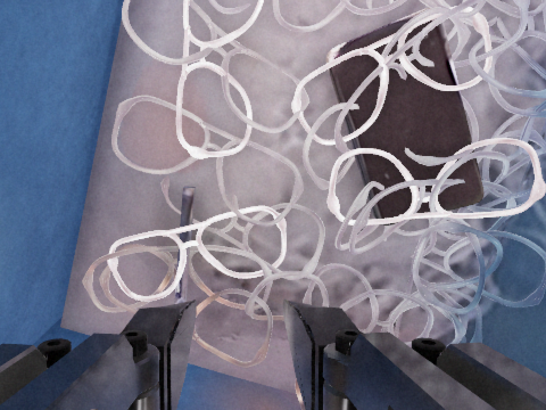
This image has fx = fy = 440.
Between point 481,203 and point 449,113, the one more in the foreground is point 449,113.
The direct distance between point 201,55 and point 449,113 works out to 17.0 centimeters.
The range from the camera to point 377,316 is 34.0 centimeters.
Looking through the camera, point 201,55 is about 29.0 centimeters away.
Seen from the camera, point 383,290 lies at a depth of 32.2 centimeters.
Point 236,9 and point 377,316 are 24.6 centimeters apart.
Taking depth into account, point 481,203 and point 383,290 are 11.1 centimeters apart.
